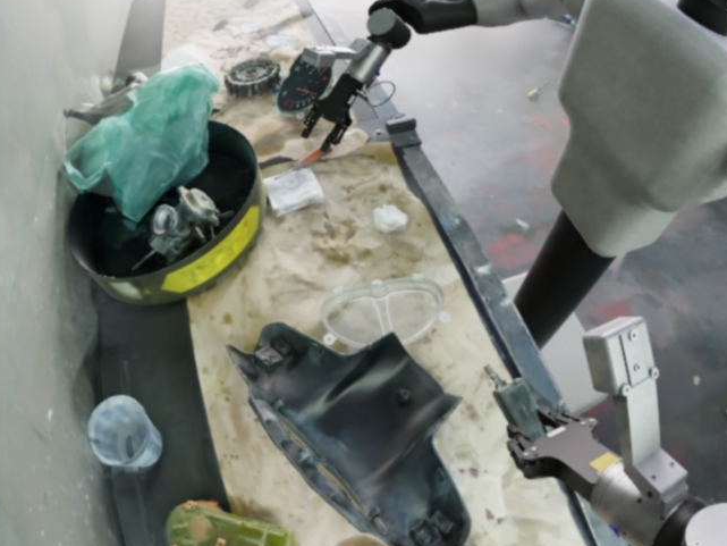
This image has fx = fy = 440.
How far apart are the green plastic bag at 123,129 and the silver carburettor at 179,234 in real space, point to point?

About 282 mm, straight-line.

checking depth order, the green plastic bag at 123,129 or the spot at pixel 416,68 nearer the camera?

The green plastic bag at 123,129, it seems.

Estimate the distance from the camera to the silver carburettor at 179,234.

I'd say 661 mm.

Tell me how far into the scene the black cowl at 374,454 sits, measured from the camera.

Estimated at 545 mm.

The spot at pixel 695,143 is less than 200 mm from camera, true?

no

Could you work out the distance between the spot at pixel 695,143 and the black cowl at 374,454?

About 544 mm, straight-line.

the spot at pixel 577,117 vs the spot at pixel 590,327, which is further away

The spot at pixel 590,327 sits farther back.

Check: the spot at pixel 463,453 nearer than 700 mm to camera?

yes

